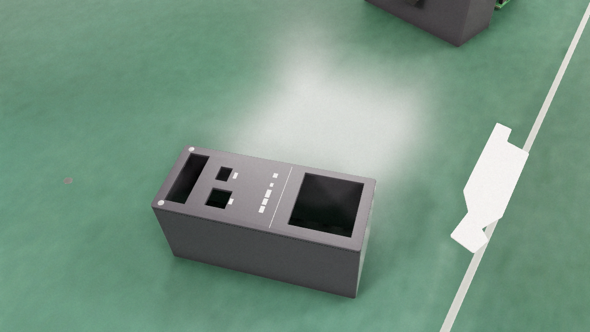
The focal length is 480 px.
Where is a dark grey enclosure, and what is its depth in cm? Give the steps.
Position in the image: (255, 217)
Edges: (156, 194), (368, 239)
Size in pixels = √((368 - 156)² + (239 - 194)²) = 217 px
Physical size ≈ 9.8 cm
Distance from the camera = focal length · physical size / size in pixels = 480 · 9.8 / 217 = 21.7 cm
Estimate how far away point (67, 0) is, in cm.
42.7
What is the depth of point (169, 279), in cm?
24.2
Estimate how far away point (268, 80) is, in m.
0.341
